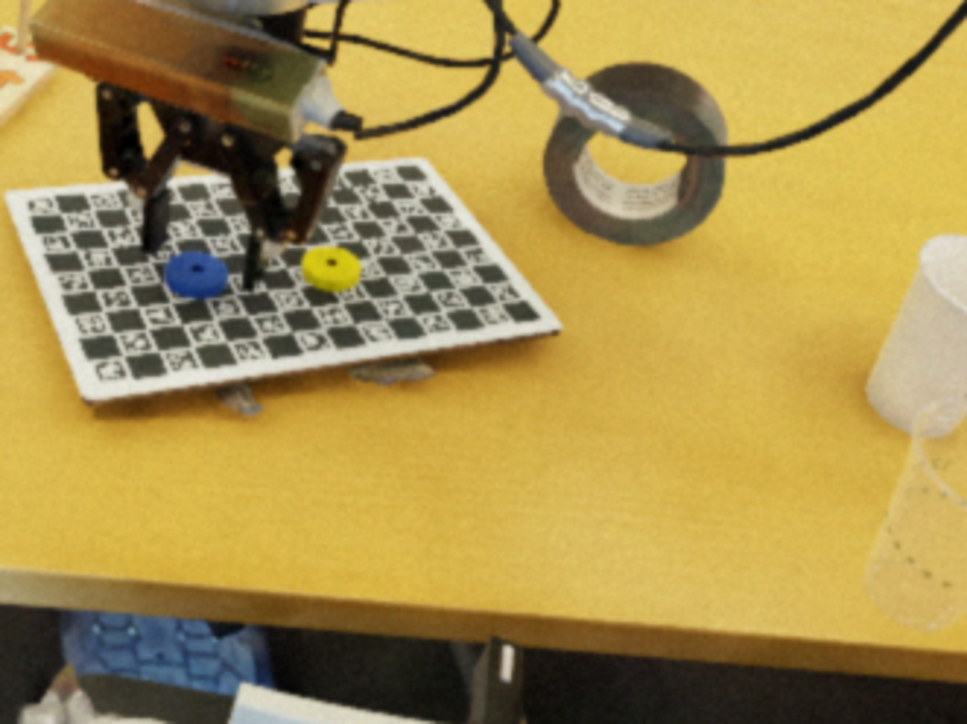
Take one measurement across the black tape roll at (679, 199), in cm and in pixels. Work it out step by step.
Physical size ≈ 11.9 cm
Edges: (544, 163), (710, 212)
Apparent size = √((710 − 544)² + (212 − 163)²) = 173 px
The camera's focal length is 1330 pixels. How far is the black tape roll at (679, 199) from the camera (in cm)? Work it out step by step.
Distance = focal length × physical size / apparent size = 1330 × 11.9 / 173 = 91.5 cm
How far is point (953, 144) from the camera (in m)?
1.173
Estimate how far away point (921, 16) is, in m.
1.380
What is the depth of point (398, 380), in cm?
78.3
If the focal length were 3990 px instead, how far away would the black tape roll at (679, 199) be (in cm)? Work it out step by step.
Distance = focal length × physical size / apparent size = 3990 × 11.9 / 173 = 274.5 cm
